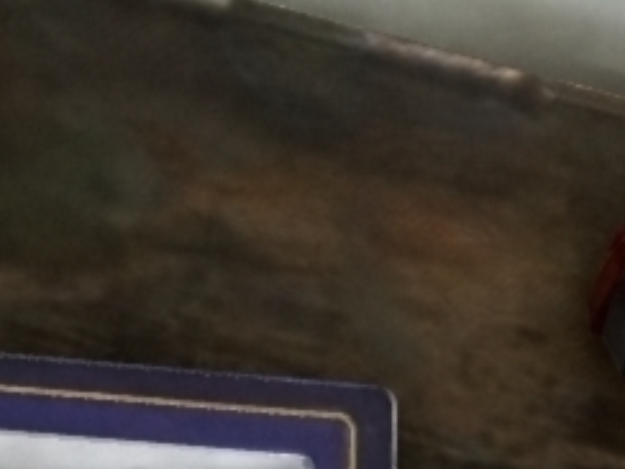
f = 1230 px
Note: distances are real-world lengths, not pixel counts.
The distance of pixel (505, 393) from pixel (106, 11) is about 14.3 centimetres.
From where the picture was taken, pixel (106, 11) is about 32.6 centimetres away.
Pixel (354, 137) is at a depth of 31.6 centimetres.
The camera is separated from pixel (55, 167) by 30.5 centimetres.
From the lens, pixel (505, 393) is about 29.1 centimetres away.
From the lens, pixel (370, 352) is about 29.2 centimetres away.
